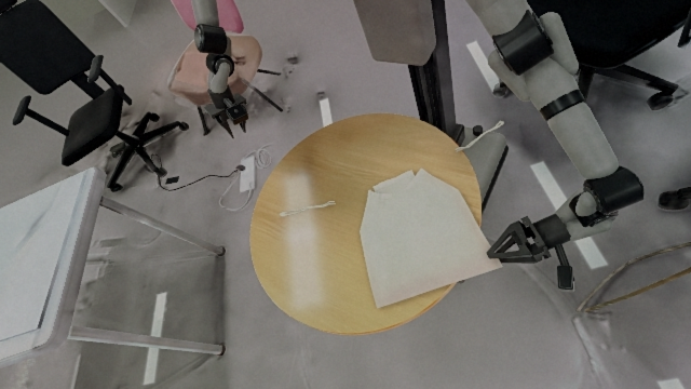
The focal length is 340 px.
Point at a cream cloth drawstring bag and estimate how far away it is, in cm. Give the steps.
Location: (421, 219)
Edges: (402, 173), (439, 287)
Size in pixels = sqrt((439 - 402)^2 + (287 - 173)^2) = 120 px
True size: about 29.1 cm
Depth = focal length * true size / size in pixels = 340 * 29.1 / 120 = 82.5 cm
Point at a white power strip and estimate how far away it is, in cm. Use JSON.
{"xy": [245, 164], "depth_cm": 211.3}
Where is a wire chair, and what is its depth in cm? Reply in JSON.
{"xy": [641, 290], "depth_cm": 97.2}
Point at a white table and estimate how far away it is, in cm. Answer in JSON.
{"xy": [64, 283], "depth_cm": 100.5}
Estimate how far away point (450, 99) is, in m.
1.245
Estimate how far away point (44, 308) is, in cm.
97.5
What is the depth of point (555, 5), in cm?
131.9
